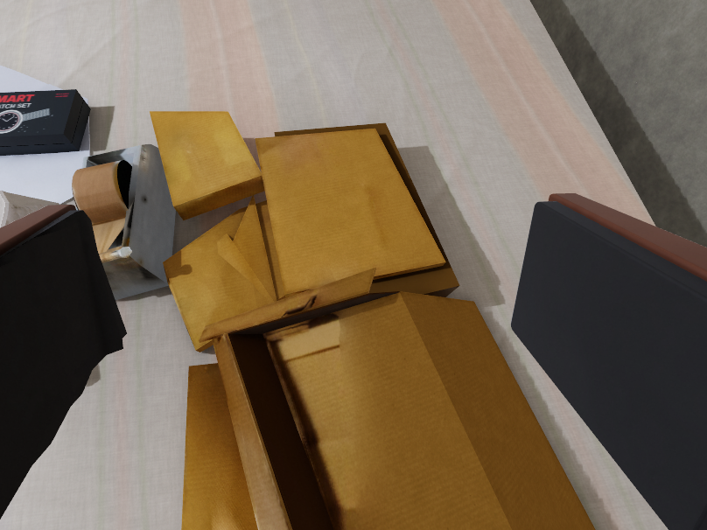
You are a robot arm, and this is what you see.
Distance and direction, both horizontal and vertical, from the gripper's aim to the open brown cardboard box at column 334, row 435? Roughly is fine.
Right: 2 centimetres; down: 27 centimetres.

For alignment with the surface at column 488, row 492, how should the TCP move across and up or down in its own frame? Roughly is fine.
Right: 15 centimetres; down: 30 centimetres.

sideways + vertical offset from gripper axis to the surface at column 226, row 429
Roughly is fine.
Left: 9 centimetres; down: 32 centimetres.

Give the end-effector-frame move to the surface at column 316, row 366, all three parts. Roughly is fine.
Right: 0 centimetres; down: 23 centimetres; forward: 23 centimetres.

